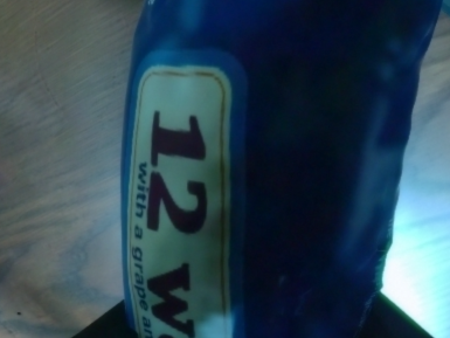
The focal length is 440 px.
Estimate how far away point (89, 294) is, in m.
0.245
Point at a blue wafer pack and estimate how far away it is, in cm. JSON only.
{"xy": [337, 14], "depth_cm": 5.0}
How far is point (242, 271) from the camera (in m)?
0.060
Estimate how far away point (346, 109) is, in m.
0.054
